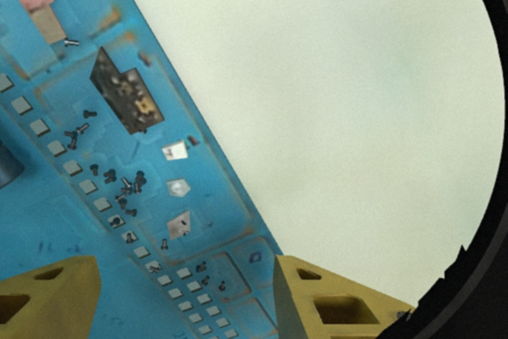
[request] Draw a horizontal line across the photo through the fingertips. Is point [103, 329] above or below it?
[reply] below
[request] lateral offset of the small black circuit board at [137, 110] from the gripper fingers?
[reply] 1.6 centimeters left
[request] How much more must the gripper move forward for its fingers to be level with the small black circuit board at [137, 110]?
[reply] roughly 2.7 centimeters
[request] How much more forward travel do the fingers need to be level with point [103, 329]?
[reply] roughly 2.5 centimeters
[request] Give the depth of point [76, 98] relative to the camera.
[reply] roughly 10.9 centimeters
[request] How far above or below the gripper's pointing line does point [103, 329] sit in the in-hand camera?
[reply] 6.6 centimeters down
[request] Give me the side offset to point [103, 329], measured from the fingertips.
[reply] 4.3 centimeters left
